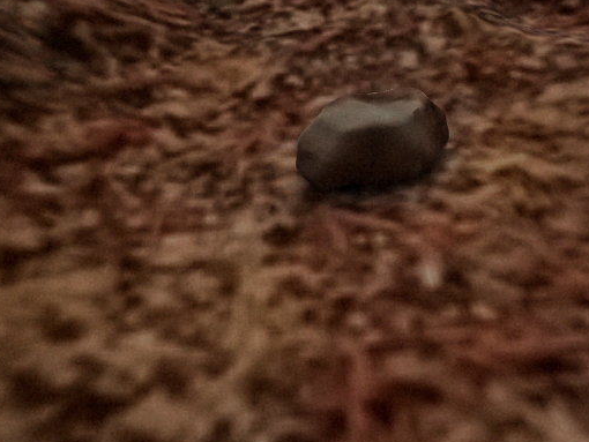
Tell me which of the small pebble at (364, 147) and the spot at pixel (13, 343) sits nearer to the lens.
The spot at pixel (13, 343).
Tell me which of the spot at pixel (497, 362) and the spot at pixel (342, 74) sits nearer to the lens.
The spot at pixel (497, 362).
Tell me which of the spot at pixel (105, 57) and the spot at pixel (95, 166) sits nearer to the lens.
The spot at pixel (95, 166).
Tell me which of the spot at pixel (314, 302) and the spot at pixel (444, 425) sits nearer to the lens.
The spot at pixel (444, 425).
